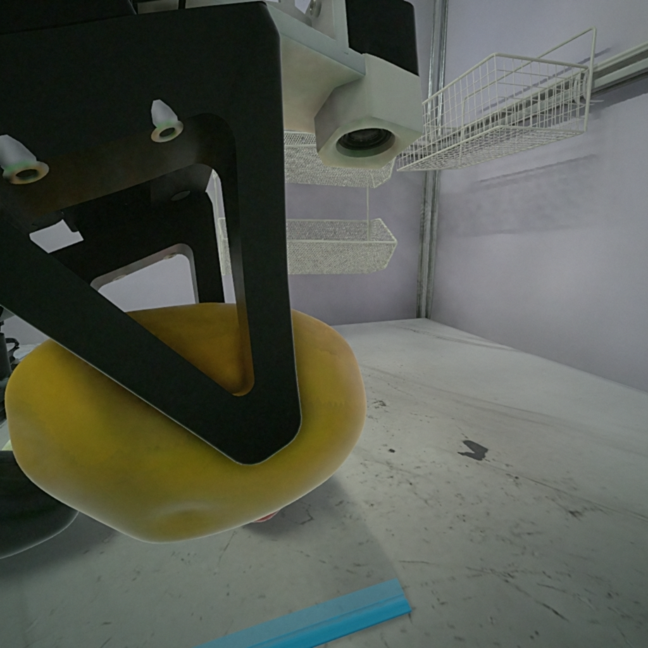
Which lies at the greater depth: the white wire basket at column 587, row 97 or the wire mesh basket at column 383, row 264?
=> I'd go with the wire mesh basket.
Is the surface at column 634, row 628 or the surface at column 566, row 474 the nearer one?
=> The surface at column 634, row 628 sits closer.
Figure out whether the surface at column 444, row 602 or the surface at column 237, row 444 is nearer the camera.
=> Pretty sure it's the surface at column 237, row 444.
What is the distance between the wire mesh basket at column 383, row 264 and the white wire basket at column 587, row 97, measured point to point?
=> It's about 0.381 m.
